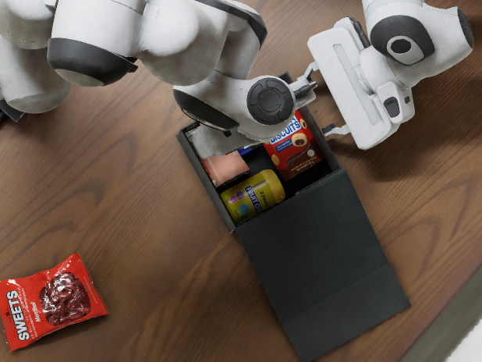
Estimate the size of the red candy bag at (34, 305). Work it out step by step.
True size ≈ 15.5 cm
Edge pixels: (0, 318), (92, 283)
Size in the image = √((92 - 0)² + (318 - 283)²) = 98 px
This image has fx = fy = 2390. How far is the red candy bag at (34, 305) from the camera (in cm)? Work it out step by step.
Depth = focal length · true size / size in the image = 2390 · 15.5 / 98 = 378.0 cm
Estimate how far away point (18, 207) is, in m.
3.797
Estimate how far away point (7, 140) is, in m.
3.807
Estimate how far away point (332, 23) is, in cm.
390.1
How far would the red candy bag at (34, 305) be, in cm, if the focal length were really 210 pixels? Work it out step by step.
Depth = focal length · true size / size in the image = 210 · 15.5 / 98 = 33.2 cm
